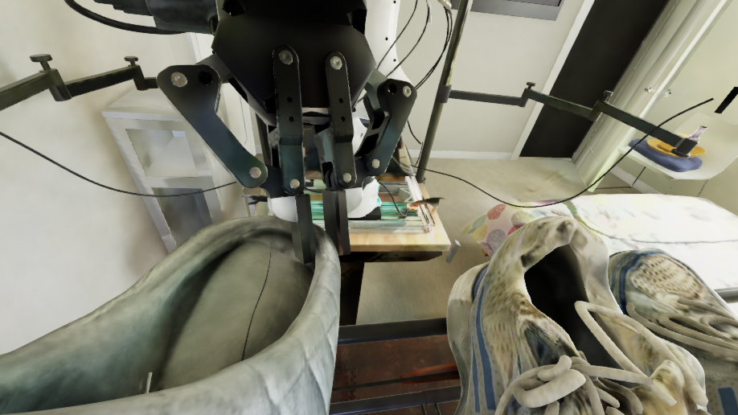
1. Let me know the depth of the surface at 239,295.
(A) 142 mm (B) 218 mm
A
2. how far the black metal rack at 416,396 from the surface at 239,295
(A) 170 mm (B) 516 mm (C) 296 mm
C
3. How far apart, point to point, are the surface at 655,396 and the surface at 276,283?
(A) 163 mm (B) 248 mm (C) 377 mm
A
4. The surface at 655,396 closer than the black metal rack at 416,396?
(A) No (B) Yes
B
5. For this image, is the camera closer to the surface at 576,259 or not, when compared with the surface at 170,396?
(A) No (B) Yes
A
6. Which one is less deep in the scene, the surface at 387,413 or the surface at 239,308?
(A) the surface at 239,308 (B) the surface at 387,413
A
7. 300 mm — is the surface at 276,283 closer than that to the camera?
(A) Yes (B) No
A
